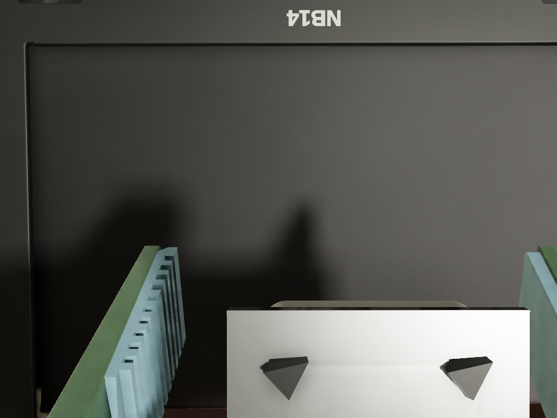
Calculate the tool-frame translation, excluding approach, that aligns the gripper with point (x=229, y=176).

2.2 inches left; 2.4 inches down

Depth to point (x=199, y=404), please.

16.0 inches

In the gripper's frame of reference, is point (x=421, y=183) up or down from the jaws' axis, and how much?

2.6 inches down

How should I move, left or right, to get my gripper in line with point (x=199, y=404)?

left

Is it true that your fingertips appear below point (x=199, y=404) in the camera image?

no

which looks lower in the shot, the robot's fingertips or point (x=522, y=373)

point (x=522, y=373)

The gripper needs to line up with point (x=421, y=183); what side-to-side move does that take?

1.7 inches right

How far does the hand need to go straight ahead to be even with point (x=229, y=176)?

8.5 inches

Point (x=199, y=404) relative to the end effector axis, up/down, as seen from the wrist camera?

6.9 inches down

